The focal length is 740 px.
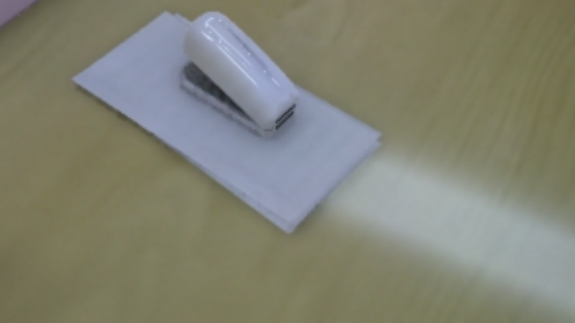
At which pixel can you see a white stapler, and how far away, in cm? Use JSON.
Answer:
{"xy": [243, 69], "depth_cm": 33.3}

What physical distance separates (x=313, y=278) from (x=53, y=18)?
205 mm

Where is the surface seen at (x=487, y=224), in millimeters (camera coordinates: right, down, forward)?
(89, 28, 335)

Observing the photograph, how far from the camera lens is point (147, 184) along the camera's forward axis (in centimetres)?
33.1

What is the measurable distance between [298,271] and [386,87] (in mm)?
121

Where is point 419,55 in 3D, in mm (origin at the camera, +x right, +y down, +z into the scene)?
(71, -57, 402)

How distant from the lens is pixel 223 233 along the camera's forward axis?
12.53 inches

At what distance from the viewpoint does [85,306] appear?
290 millimetres

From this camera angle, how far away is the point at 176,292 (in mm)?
298

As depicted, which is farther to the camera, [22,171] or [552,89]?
[552,89]

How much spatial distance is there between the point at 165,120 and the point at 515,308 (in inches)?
6.89

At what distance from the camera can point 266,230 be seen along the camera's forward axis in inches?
12.66

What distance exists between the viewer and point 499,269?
32.1cm

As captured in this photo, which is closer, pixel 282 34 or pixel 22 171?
pixel 22 171

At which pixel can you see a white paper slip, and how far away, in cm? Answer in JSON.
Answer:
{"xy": [306, 151], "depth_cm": 34.5}

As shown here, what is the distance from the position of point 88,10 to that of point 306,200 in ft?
0.561

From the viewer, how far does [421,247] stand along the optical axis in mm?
324

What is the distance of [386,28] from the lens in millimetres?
414

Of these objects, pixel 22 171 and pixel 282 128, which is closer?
pixel 22 171
